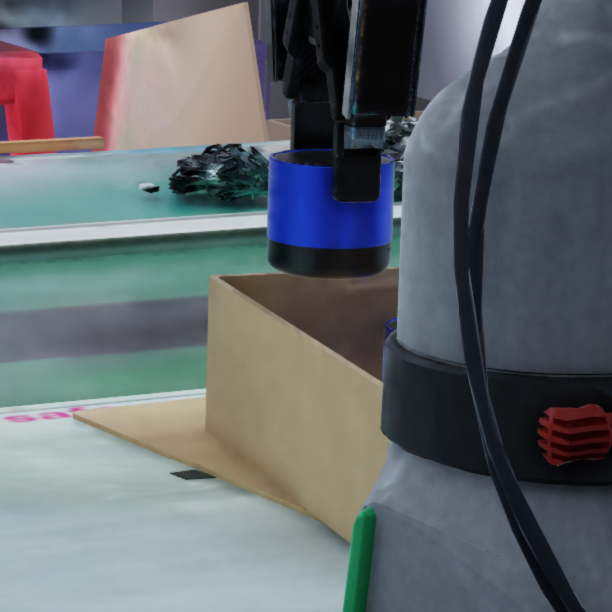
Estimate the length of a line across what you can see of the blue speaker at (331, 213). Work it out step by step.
True span ≈ 5.9 cm
Edge pixels: (267, 211), (392, 216)
Span in the image = sqrt((392 - 267)^2 + (216 - 211)^2) = 125 px
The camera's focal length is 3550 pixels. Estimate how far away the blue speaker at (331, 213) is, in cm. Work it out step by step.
Distance from the camera = focal length * true span / span in the image = 3550 * 5.9 / 125 = 167.6 cm
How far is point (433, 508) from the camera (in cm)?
124.1
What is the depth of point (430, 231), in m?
1.240
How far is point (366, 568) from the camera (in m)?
1.263
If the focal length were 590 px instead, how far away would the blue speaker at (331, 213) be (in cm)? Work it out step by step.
Distance from the camera = focal length * true span / span in the image = 590 * 5.9 / 125 = 27.8 cm
